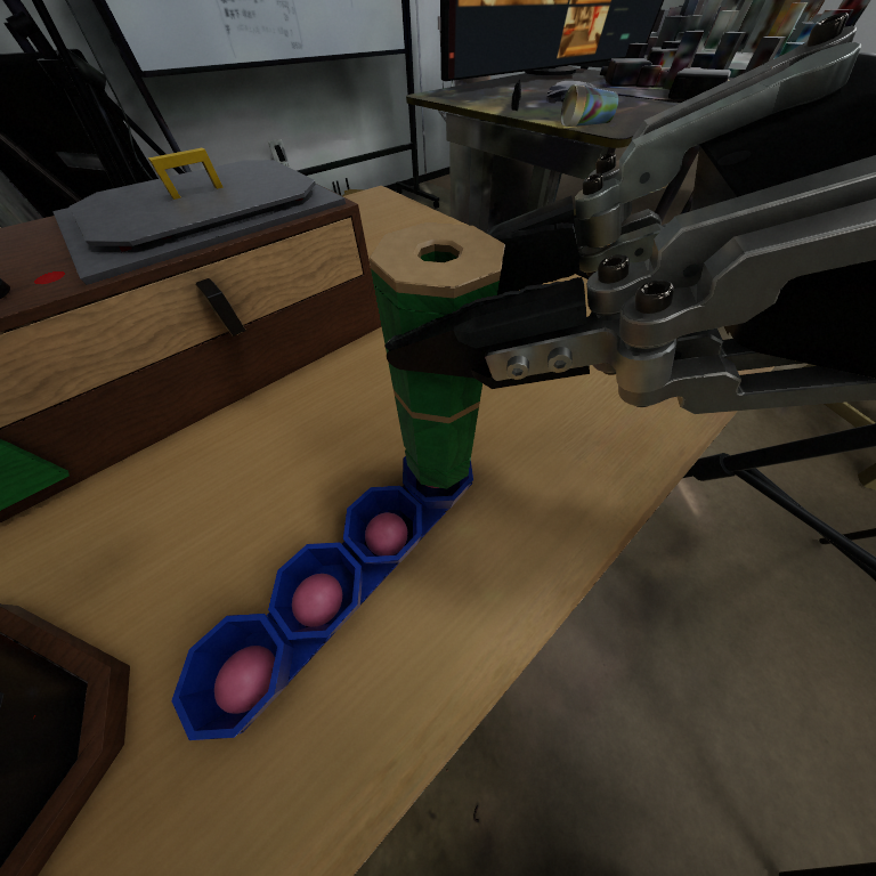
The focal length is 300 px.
Along the viewing direction, how far away is the pink ball at (313,597) in metres? A rough figure will do. Format: JSON
Answer: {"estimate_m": 0.16}
Wider than 0.05 metres? I mean the pink ball at (313,597). Format: JSON
Answer: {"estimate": false}
For the lid at (243,185) and the octagonal tray at (100,688), whose distance to the camera is larger? Format: JSON
Answer: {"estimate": "lid"}
If you measured straight from the lid at (243,185) to the octagonal tray at (100,688) with a ruler, what would you get in metres? A rough figure will do. Format: JSON
Answer: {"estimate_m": 0.33}
What depth would a depth sensor at the camera report for the green octagonal cylinder at (412,267) in metres? A rough figure will do. Format: JSON
Answer: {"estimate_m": 0.08}
